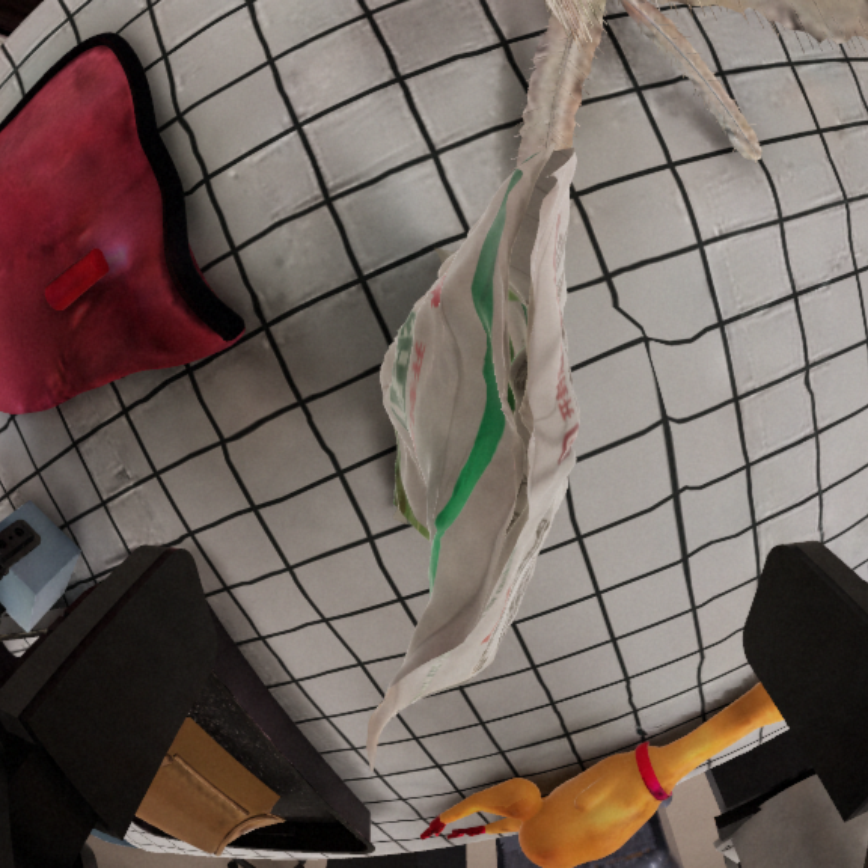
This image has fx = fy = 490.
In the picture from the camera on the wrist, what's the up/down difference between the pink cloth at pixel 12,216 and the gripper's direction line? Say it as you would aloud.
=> one hundred two millimetres up
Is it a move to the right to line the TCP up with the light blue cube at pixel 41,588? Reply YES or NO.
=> NO
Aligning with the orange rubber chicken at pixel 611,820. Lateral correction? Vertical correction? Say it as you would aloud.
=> ninety-six millimetres to the right, two hundred eighty millimetres down
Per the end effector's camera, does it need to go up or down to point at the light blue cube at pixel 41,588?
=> down
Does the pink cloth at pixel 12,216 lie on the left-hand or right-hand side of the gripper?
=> left
